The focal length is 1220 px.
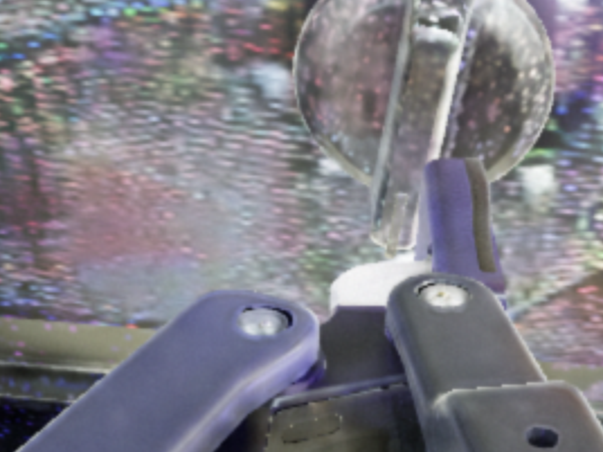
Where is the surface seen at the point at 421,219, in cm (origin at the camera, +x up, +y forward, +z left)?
(0.1, 16.2, -1.6)

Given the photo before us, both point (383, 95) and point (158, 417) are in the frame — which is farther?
point (383, 95)

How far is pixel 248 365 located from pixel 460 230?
0.133ft

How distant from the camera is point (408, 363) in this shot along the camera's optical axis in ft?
0.373

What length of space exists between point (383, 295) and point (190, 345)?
28 millimetres

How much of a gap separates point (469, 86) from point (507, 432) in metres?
0.106

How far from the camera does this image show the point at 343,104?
0.655ft

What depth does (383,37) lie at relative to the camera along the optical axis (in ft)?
0.629

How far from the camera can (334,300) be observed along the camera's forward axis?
0.440 ft

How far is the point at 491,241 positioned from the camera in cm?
14.0

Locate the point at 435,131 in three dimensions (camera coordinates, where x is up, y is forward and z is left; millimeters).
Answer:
(14, 183, -20)

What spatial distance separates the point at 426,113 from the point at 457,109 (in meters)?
0.017

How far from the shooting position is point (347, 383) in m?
0.119

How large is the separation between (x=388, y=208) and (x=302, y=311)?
0.073 metres

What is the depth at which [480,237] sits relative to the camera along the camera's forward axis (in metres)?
0.140

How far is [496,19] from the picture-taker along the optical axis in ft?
0.619

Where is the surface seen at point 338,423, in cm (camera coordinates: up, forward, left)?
(-1.9, 11.9, -0.4)

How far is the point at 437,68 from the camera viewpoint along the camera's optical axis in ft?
0.578
